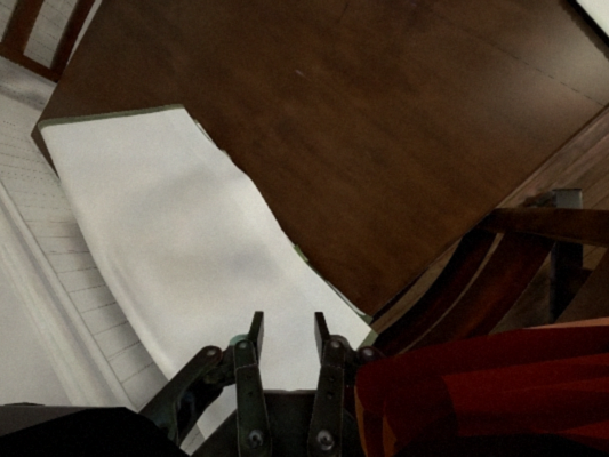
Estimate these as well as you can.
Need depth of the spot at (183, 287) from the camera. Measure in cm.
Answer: About 28.1cm from the camera.
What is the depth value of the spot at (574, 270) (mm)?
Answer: Depth: 826mm.
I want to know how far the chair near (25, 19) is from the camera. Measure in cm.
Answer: 55.1cm.
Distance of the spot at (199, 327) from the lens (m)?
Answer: I'd estimate 0.271m.
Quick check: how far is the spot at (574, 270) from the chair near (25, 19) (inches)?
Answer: It's about 74.2in.
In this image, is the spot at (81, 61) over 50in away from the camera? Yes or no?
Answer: No
